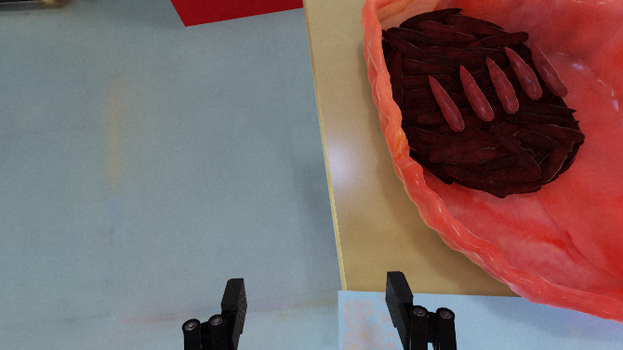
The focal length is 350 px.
- the red chili near <450, 116> depth from viewpoint (centimetres): 26.6
- the spot at <582, 188> observed depth (centimetres): 27.9
- viewer distance to the spot at <607, 155> (centimetres): 28.3
- the spot at <468, 77>–the red chili near <450, 116> distance (centimetres): 3.7
- the spot at <468, 77> camera depth (centimetres): 27.5
- depth at the spot at <569, 198> (centimetres): 27.7
